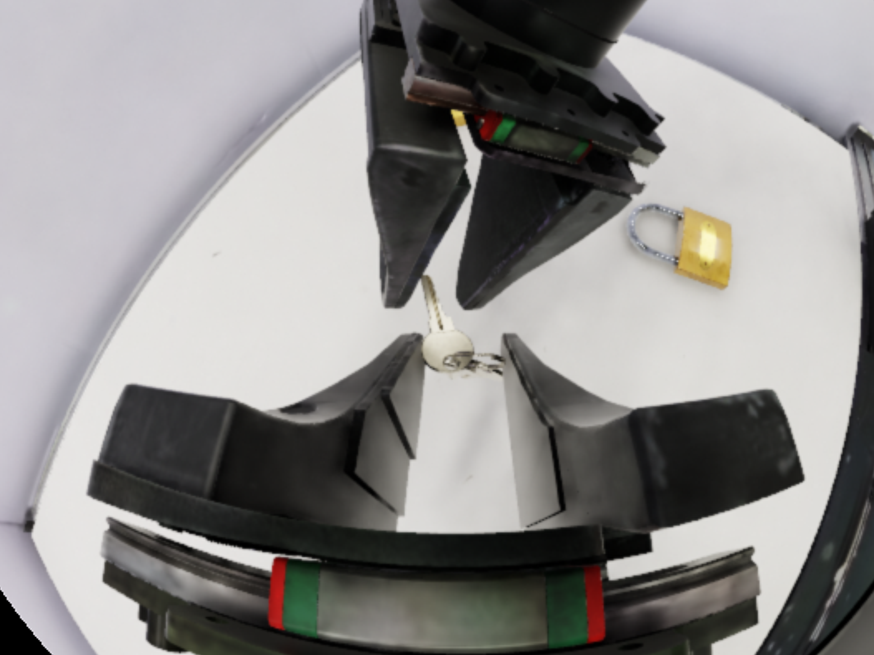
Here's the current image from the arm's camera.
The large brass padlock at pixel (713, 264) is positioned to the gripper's right.
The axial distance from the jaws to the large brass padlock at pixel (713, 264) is 11.1 centimeters.
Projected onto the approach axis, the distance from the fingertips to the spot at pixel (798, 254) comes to 12.8 centimeters.
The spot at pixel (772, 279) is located 32.2 centimeters from the end effector's fingertips.
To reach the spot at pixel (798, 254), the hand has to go right.
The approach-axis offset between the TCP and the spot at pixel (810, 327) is 5.4 centimeters.
